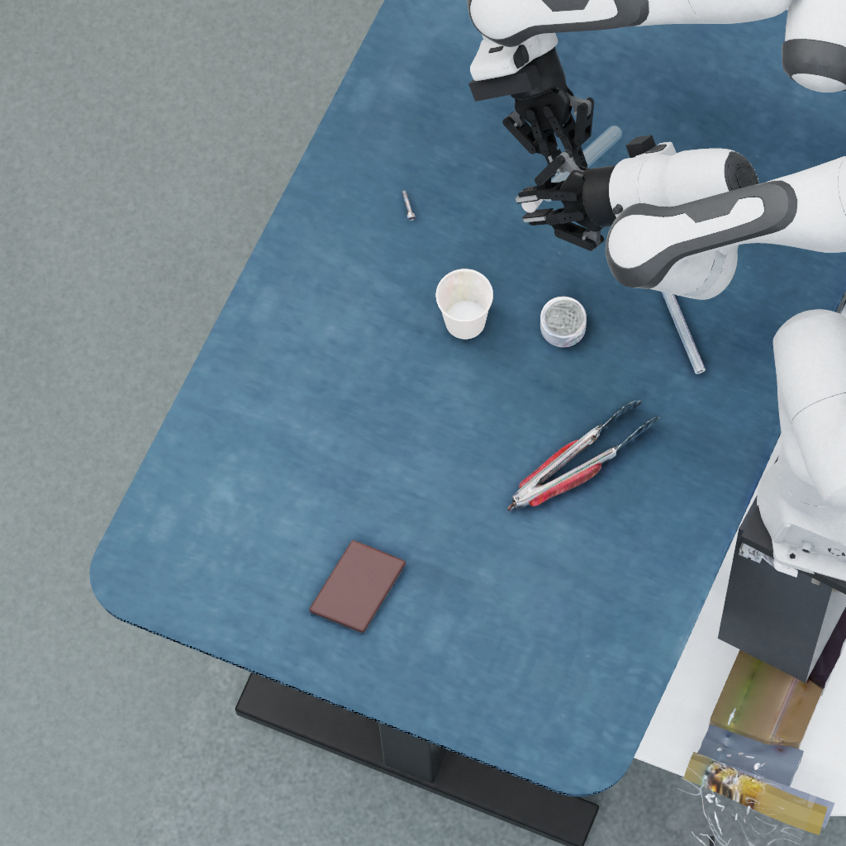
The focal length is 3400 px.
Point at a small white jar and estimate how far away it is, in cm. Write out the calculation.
Pixel: (558, 313)
Edges: (563, 296), (563, 343)
Apparent size = 343 - 296 = 47 px
Physical size ≈ 6.3 cm
Distance from the camera = focal length * physical size / apparent size = 3400 * 6.3 / 47 = 455.7 cm
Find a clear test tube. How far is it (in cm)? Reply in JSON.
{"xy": [598, 151], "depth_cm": 442.5}
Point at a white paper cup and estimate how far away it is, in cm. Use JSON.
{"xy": [470, 289], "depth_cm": 449.7}
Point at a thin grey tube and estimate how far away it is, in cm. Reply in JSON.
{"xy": [693, 358], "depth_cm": 448.0}
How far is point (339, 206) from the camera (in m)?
4.586
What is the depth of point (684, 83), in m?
4.640
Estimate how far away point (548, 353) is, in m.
4.503
